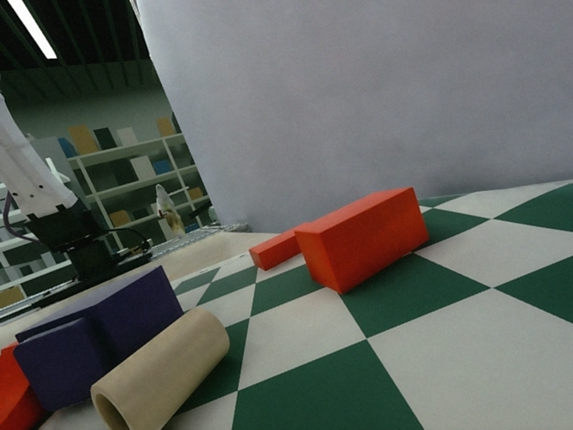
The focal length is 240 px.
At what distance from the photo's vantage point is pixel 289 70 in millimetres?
262

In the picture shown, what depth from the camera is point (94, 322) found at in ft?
0.272

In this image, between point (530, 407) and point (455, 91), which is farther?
point (455, 91)

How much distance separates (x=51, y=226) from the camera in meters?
0.417

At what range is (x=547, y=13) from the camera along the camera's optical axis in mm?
108

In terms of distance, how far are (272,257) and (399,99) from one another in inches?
5.76

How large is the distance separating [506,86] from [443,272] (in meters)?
0.118

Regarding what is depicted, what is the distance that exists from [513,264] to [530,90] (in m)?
0.107

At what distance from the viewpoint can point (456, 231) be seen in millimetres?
106

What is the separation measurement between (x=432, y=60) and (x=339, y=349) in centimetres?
17.6

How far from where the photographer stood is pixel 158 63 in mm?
732

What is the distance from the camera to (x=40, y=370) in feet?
0.264

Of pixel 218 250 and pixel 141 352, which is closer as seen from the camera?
pixel 141 352

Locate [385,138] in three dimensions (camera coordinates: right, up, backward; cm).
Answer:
(8.1, 6.3, -19.8)

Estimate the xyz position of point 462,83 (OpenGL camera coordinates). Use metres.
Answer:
(0.104, 0.078, -0.143)

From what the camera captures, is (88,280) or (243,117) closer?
(243,117)

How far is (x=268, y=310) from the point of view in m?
0.104
